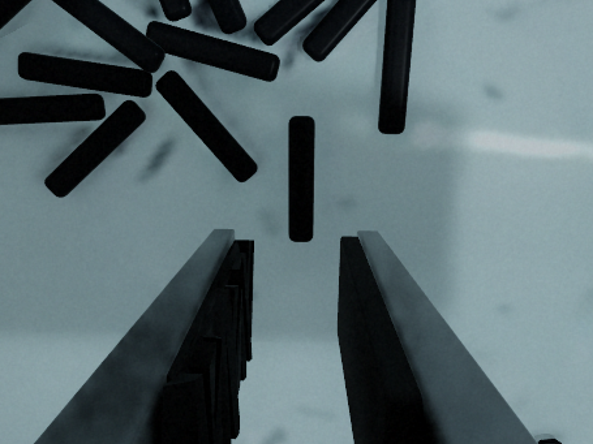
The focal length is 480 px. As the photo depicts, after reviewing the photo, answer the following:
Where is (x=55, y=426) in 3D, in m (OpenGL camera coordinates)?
(-0.018, -0.015, -0.034)

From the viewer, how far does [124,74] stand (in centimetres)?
9.2

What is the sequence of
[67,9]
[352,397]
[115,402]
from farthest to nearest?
[67,9]
[352,397]
[115,402]

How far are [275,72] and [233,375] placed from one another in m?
0.058

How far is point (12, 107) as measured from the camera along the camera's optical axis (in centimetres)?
9.3

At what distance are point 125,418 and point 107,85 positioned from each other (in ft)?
0.244

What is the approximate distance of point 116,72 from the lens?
0.092 m

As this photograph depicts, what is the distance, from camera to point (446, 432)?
0.034 metres

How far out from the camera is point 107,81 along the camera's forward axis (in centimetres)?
9.2

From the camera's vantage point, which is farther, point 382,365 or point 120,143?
point 120,143

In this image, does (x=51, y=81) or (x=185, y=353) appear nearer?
(x=185, y=353)

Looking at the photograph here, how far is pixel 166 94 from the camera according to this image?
9.3 centimetres

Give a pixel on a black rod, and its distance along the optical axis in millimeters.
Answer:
[300, 147], 95 millimeters

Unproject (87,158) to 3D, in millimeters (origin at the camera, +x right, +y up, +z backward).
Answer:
(-42, 13, -96)

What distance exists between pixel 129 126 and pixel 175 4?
2.5 centimetres

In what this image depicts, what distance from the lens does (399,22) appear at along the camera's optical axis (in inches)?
3.50

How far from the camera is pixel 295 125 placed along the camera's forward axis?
0.308 ft
